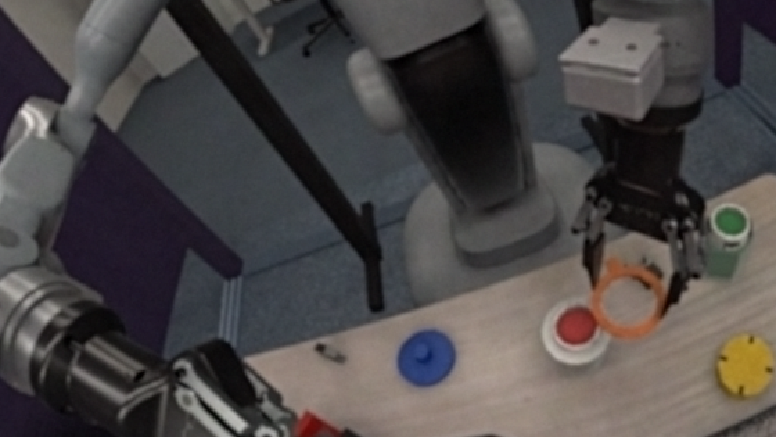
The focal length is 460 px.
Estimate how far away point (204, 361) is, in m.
0.18
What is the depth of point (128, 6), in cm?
48.4
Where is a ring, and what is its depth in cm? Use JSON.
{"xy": [610, 326], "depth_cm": 33.1}
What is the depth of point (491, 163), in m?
0.75
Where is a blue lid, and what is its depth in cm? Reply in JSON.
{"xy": [415, 361], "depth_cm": 51.0}
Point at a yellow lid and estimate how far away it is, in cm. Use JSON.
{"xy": [735, 376], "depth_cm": 29.7}
